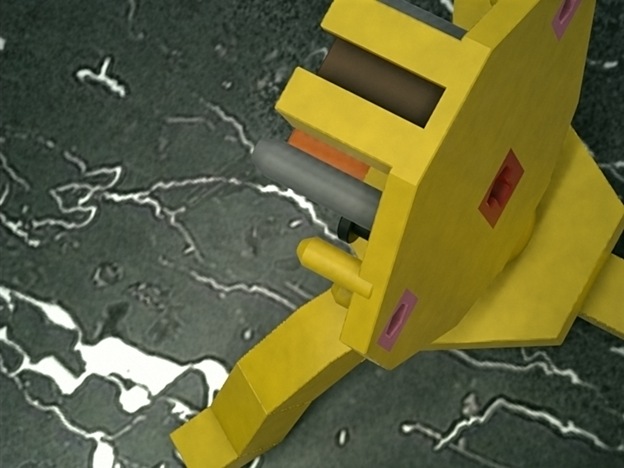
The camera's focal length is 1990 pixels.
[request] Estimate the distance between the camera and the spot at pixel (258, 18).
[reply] 564 millimeters
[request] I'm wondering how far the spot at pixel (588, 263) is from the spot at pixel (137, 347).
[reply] 145 millimeters
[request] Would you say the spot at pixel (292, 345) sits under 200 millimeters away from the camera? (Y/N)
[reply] N
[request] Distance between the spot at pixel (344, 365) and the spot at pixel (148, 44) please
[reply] 126 millimeters
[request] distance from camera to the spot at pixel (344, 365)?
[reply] 498 millimeters
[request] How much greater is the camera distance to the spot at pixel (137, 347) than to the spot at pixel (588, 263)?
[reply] 86 millimeters
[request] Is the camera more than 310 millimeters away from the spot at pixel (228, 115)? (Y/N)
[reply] Y
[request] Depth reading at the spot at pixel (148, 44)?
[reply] 570 millimeters
